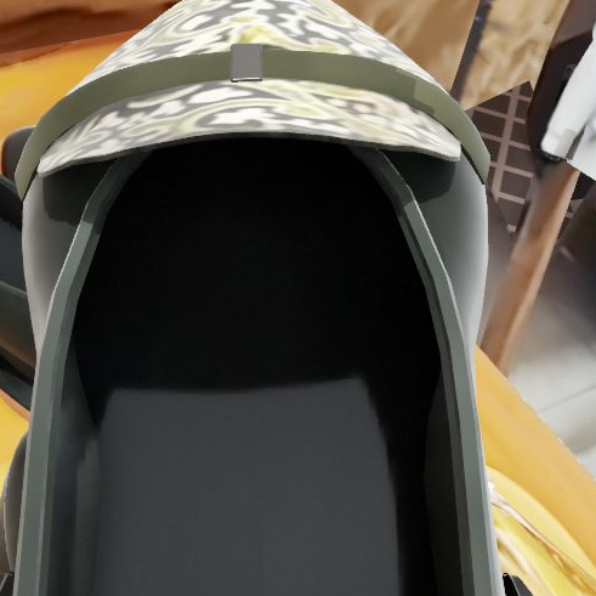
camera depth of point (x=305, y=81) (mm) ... 137
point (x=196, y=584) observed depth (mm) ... 132
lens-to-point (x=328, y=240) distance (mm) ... 181
